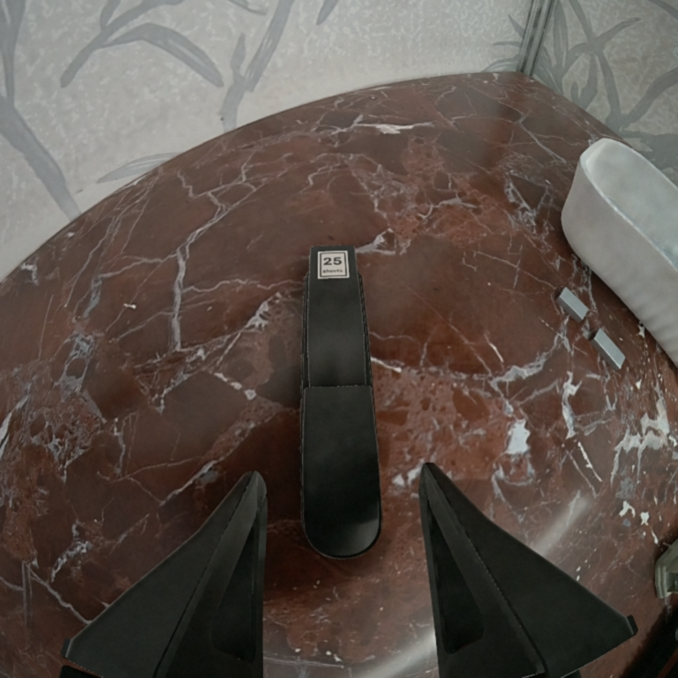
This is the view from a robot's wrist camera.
Checking: how far is the spot at pixel (x=458, y=447) from my camera right now? In centimetres, please. Reply in plain English.
Around 15.8 centimeters.
Kindly provide the distance between the spot at pixel (x=304, y=553) and the spot at pixel (x=127, y=194). In centimetres, please. Reply in plain English.
About 32.2 centimeters.
How far away does the spot at pixel (x=304, y=553) sit from the point where this was shot? In centimetres, please. Reply in plain English.
Approximately 13.7 centimeters.
